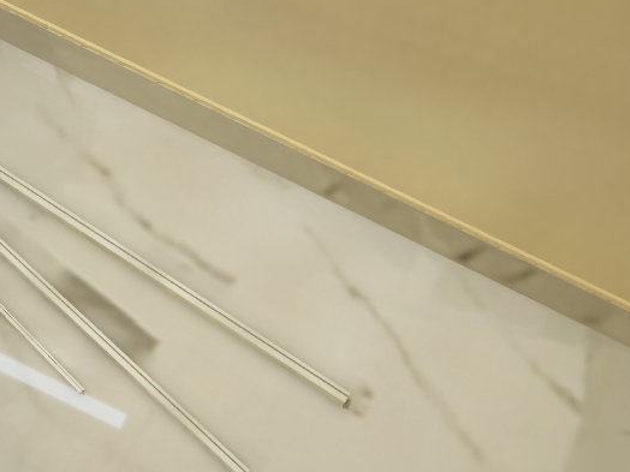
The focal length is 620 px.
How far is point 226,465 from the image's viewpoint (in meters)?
0.894

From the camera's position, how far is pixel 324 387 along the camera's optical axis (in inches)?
38.28

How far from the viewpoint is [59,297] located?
946 mm

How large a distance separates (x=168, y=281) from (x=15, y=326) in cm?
24.4

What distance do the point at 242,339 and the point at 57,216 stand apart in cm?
37.6

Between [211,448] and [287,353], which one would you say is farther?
[287,353]

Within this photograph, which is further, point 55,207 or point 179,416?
point 55,207

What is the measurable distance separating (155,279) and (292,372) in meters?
0.268

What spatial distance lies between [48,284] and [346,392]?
1.641ft

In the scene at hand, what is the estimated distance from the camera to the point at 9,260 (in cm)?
96.1

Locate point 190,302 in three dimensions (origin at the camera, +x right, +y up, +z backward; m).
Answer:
(-0.202, -0.107, -0.990)

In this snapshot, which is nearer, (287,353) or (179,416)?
(179,416)

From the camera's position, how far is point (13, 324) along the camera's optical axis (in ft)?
3.006

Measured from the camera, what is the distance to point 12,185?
1018 mm

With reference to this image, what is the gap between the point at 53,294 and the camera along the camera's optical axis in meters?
0.946

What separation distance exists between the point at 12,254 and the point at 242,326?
0.388 metres

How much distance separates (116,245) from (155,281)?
0.091 metres

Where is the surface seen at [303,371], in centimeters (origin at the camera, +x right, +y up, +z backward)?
(-2.0, -21.3, -97.7)

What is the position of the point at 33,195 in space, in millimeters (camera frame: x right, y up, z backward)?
(-479, 69, -1018)

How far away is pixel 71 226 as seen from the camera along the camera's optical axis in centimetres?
101.5

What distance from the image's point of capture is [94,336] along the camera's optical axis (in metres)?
0.929
